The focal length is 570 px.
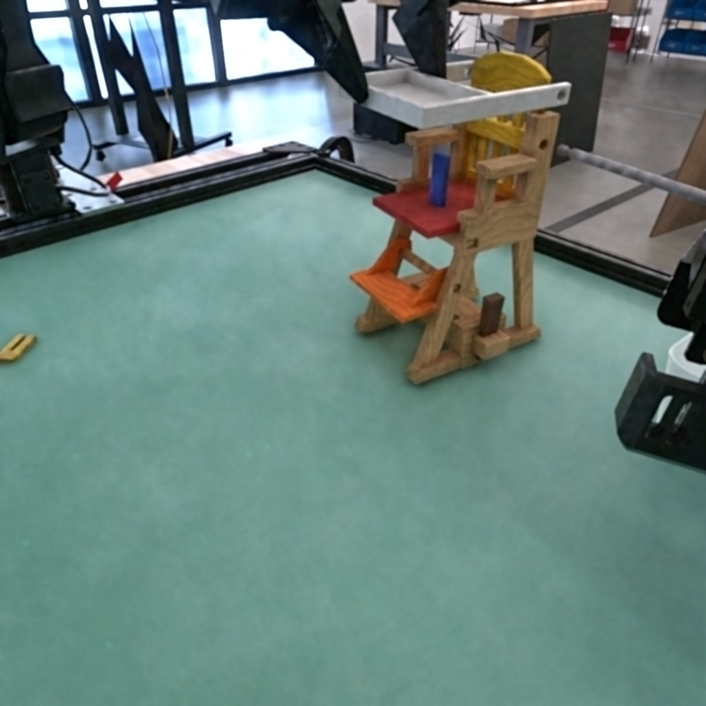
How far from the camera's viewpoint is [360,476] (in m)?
0.35

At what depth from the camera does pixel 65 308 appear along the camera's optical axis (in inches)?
20.25

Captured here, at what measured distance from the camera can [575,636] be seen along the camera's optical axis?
0.890ft

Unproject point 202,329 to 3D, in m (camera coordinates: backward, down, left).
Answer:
(-0.486, -0.020, 0.129)

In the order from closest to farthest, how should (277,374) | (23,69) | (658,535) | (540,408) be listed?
(658,535) → (540,408) → (277,374) → (23,69)

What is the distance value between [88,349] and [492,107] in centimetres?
35.3

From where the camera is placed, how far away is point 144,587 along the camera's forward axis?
0.958ft

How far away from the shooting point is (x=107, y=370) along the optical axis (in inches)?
17.31

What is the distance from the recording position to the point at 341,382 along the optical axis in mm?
428

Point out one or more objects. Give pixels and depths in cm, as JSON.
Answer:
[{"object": "post", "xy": [438, 200], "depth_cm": 39.6}, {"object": "rod", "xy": [616, 168], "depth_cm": 32.5}, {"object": "footrest", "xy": [378, 288], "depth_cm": 42.4}, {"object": "wedge", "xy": [487, 311], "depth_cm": 41.0}, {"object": "tray", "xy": [438, 98], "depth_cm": 35.2}]

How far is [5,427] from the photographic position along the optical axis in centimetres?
38.8

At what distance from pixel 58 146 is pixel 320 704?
0.62 metres

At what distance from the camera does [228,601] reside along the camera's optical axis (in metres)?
0.29

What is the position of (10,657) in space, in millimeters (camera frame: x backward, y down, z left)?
(-263, 141, 158)

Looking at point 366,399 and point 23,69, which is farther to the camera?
point 23,69

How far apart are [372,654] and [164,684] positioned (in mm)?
94

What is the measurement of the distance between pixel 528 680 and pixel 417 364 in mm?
220

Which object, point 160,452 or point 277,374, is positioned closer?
point 160,452
